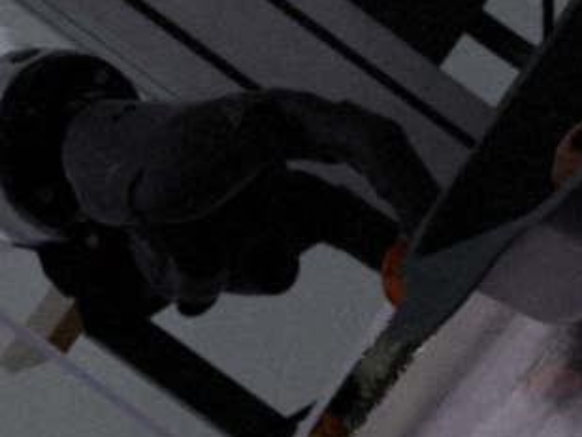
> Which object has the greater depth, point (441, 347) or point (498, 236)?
point (441, 347)
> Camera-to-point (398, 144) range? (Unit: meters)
1.28
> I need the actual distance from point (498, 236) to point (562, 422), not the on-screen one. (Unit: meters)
0.08
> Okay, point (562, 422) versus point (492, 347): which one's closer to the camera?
point (562, 422)
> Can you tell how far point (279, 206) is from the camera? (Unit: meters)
1.29
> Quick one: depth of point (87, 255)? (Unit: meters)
1.37
